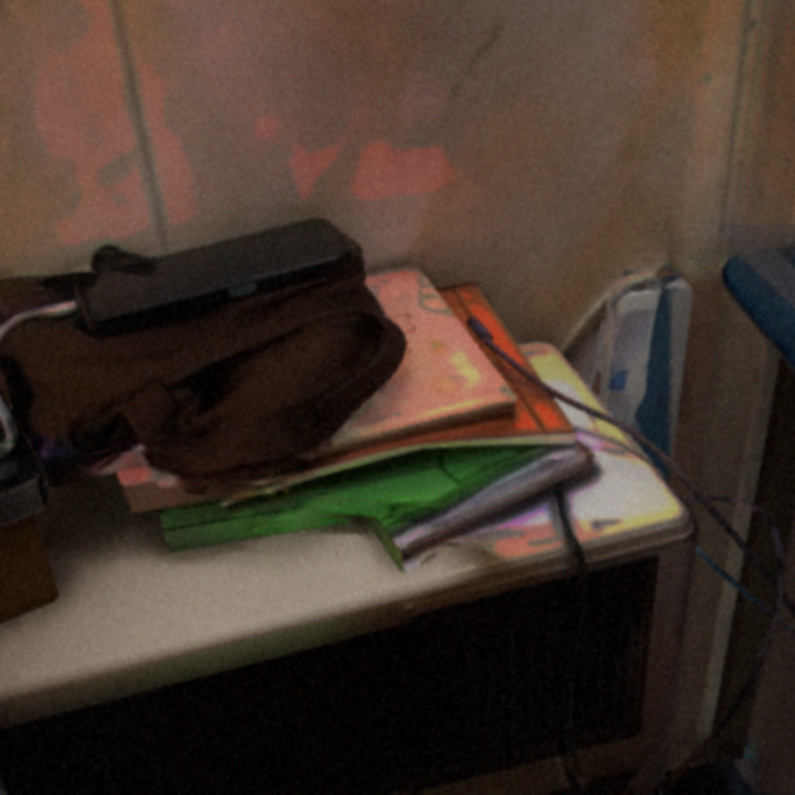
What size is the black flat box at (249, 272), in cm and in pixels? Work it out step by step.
Physical size ≈ 17.3 cm
Edge pixels: (83, 314), (361, 245)
Apparent size = √((361 - 83)² + (314 - 245)²) = 286 px
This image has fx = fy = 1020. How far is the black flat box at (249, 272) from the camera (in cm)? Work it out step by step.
Depth = focal length · physical size / apparent size = 1020 · 17.3 / 286 = 61.7 cm
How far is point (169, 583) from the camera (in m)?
0.58
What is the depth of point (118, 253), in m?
0.67
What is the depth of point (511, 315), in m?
0.76
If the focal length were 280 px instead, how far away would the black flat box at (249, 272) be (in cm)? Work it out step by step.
Depth = focal length · physical size / apparent size = 280 · 17.3 / 286 = 16.9 cm
